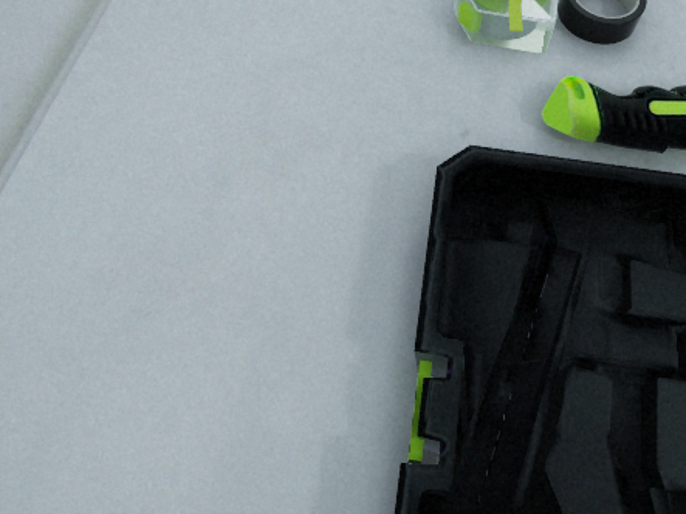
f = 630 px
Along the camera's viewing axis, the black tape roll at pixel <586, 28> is 0.352m out.
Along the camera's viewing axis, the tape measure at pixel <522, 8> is 0.340m out.
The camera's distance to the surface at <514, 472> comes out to 0.264m.
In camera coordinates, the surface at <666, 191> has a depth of 0.288m.
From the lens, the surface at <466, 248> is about 0.286m away.
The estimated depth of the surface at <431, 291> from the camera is 0.269m.
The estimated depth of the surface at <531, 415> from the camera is 0.270m.
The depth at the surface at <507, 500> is 0.260m.
